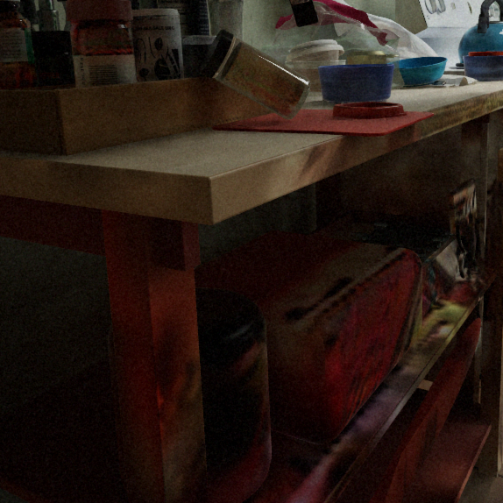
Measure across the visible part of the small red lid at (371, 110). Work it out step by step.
Real size ≈ 7.5 cm
Opposite edges: (333, 110), (403, 110)
Size in the image = 403 - 333 = 70 px
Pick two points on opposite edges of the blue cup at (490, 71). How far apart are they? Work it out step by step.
Real size ≈ 4.9 cm
Opposite edges: (490, 56), (491, 81)
Size in the image = √((491 - 490)² + (81 - 56)²) = 25 px
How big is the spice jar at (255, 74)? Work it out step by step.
Real size ≈ 9.0 cm
Opposite edges: (225, 57), (304, 102)
Size in the image = √((304 - 225)² + (102 - 57)²) = 91 px
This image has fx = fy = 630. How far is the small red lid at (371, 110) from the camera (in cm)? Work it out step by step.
Distance from the camera = focal length · real size / size in the image = 630 · 7.5 / 70 = 67.5 cm
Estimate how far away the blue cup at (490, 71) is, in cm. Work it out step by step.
Distance from the camera = focal length · real size / size in the image = 630 · 4.9 / 25 = 123.5 cm
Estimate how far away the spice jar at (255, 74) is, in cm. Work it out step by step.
Distance from the camera = focal length · real size / size in the image = 630 · 9.0 / 91 = 62.3 cm
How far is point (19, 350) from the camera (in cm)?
90.0
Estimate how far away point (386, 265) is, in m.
0.92
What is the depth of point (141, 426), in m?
0.52
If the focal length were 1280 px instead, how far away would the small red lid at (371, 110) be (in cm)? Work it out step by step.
Distance from the camera = focal length · real size / size in the image = 1280 · 7.5 / 70 = 137.1 cm
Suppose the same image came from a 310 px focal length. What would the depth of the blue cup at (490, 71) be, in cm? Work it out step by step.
Distance from the camera = focal length · real size / size in the image = 310 · 4.9 / 25 = 60.8 cm
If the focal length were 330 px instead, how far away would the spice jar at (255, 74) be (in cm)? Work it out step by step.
Distance from the camera = focal length · real size / size in the image = 330 · 9.0 / 91 = 32.6 cm
